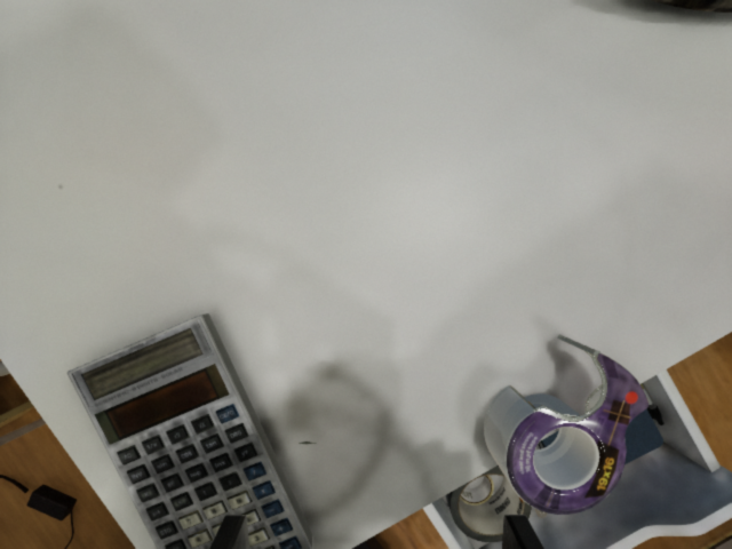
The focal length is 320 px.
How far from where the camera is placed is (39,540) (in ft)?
3.169

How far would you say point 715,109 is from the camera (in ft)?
0.499

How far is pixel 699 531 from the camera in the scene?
339mm

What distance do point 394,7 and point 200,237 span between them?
142mm

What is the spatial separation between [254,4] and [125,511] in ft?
0.854

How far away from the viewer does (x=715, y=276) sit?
0.519ft

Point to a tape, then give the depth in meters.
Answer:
[589,455], 0.143 meters

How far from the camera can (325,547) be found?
0.168 m

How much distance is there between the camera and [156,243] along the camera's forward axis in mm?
156

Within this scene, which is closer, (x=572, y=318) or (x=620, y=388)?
(x=620, y=388)

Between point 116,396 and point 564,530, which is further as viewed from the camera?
point 564,530

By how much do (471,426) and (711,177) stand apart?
0.554 feet

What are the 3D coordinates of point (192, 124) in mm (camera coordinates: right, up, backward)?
(-82, 72, -152)

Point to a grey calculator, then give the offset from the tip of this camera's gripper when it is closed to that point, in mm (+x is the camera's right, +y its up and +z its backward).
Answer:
(159, 407), offset (-101, 26, -31)

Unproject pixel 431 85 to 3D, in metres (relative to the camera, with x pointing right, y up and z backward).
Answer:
(0.031, 0.090, -0.151)

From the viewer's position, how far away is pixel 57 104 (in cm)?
15.1

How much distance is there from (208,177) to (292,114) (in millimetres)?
50

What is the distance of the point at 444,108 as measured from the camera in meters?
0.151
